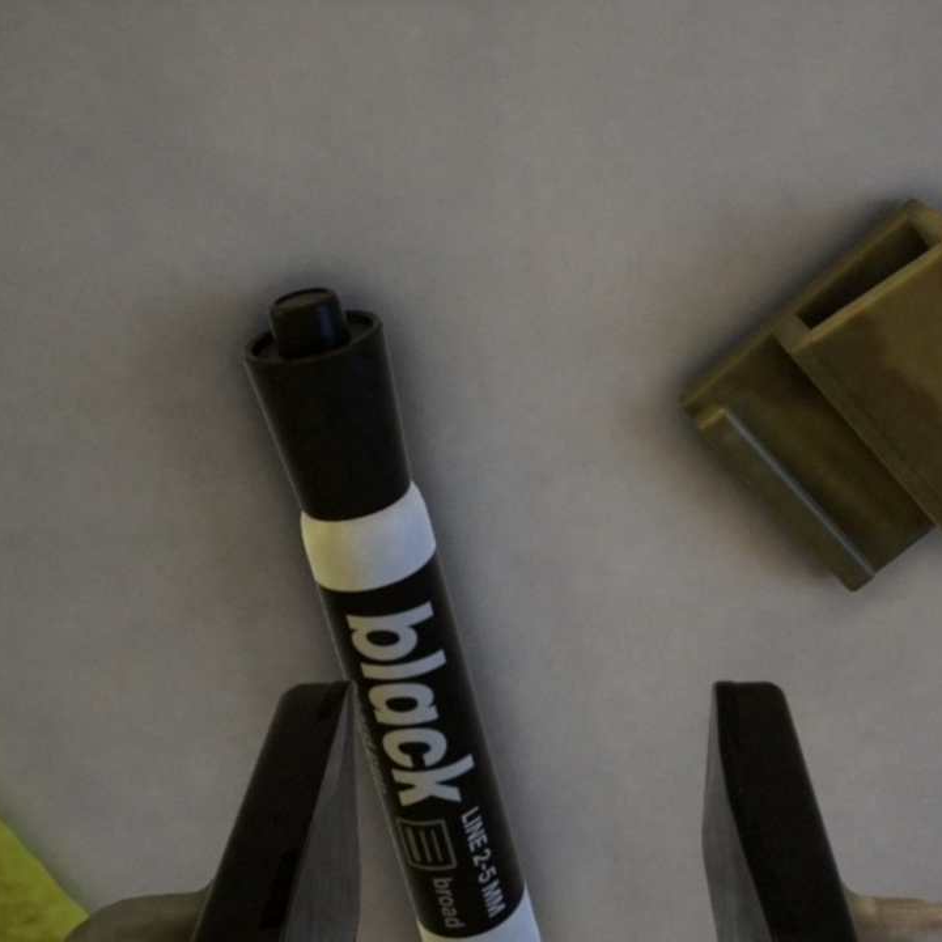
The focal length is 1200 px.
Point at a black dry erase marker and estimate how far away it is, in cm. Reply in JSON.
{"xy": [394, 640], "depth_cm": 16.3}
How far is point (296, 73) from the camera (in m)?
0.15
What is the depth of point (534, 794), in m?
0.20
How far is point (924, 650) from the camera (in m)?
0.20
